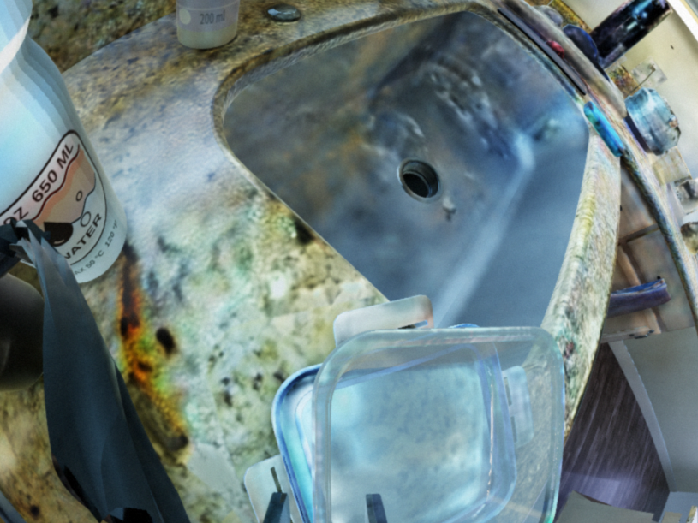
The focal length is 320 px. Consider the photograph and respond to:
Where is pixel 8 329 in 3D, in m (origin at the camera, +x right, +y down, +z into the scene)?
(-0.162, 0.028, 0.085)

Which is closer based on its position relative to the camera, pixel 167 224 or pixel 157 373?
pixel 157 373

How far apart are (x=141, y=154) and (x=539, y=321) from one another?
17.60 inches

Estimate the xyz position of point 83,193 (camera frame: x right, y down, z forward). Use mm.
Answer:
(-117, -33, 105)

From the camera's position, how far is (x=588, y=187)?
1.331ft

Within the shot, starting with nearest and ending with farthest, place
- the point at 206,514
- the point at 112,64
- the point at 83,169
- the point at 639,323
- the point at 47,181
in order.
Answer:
the point at 47,181 → the point at 83,169 → the point at 206,514 → the point at 112,64 → the point at 639,323

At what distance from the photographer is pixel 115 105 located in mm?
193

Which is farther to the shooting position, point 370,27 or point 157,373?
point 370,27

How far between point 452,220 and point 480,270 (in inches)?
4.42

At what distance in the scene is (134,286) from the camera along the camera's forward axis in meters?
0.165

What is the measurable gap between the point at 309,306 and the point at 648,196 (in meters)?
0.962

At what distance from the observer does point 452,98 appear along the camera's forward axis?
74.0cm

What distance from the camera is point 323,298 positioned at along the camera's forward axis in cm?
20.3

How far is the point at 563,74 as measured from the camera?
550 millimetres

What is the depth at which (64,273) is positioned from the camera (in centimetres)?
2.5

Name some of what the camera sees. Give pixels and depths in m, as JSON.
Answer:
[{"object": "black cylinder", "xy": [614, 52], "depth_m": 0.648}, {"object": "grey cylindrical container", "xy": [216, 10], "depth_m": 0.201}]

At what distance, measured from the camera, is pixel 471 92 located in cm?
74.6

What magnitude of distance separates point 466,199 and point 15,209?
0.678m
